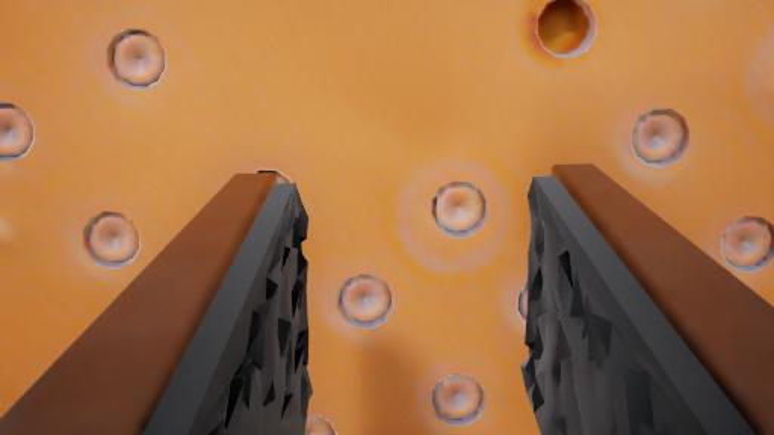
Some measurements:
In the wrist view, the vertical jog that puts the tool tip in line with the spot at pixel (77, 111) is 0.012 metres up.
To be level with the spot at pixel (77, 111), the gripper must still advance 0.033 metres.
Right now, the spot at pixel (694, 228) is 0.050 metres from the gripper tips.
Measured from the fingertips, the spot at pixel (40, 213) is 0.057 metres away.
